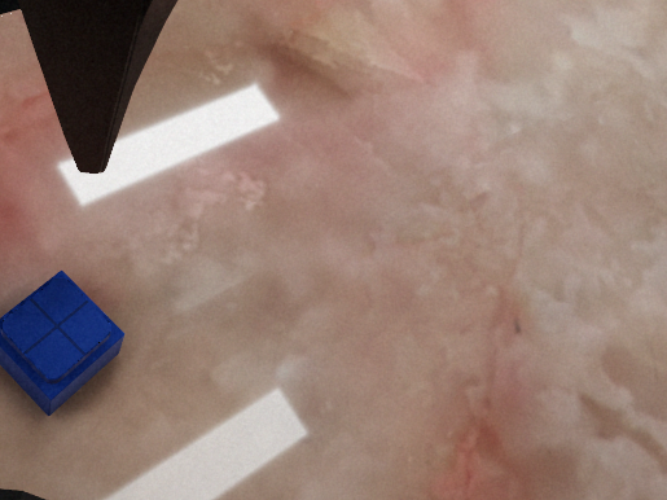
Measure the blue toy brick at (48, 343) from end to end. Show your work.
Physical span ≈ 3.7 cm
Opposite edges: (12, 378), (94, 302)
Span in the image = sqrt((94 - 12)^2 + (378 - 302)^2) = 112 px
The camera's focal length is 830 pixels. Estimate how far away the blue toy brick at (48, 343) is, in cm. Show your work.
Distance = focal length * physical span / span in the image = 830 * 3.7 / 112 = 27.4 cm
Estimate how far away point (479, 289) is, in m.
0.350
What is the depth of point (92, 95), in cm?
25.1
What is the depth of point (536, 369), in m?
0.336
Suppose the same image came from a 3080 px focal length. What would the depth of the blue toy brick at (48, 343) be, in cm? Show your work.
Distance = focal length * physical span / span in the image = 3080 * 3.7 / 112 = 101.8 cm
